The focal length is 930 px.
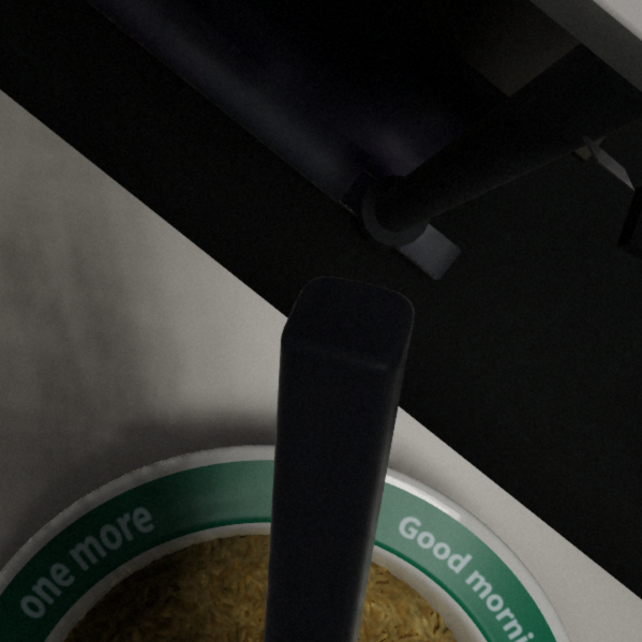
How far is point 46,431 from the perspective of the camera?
10.44 inches

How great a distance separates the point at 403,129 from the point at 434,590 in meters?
0.78

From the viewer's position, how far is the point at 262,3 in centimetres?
94.3

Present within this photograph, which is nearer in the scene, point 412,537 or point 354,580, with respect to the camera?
point 354,580

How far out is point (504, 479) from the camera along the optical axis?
1.03m

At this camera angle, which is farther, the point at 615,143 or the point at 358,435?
the point at 615,143

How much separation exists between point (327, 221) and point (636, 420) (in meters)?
0.40

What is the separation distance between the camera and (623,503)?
1.04 m

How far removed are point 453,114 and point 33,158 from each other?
2.464 ft

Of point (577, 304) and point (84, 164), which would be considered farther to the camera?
point (577, 304)

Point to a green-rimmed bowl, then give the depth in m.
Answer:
[46, 607], 0.220 m

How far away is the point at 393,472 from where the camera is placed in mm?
228

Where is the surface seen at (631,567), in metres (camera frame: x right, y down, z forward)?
(0.346, 0.275, 1.047)

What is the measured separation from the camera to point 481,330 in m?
1.02

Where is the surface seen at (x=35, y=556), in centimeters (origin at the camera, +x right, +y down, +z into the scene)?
(-7.0, 5.8, 22.0)

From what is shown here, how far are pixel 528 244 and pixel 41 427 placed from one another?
0.83 meters

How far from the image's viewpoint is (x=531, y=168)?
54.3 centimetres

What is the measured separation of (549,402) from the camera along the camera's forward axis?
1034 mm
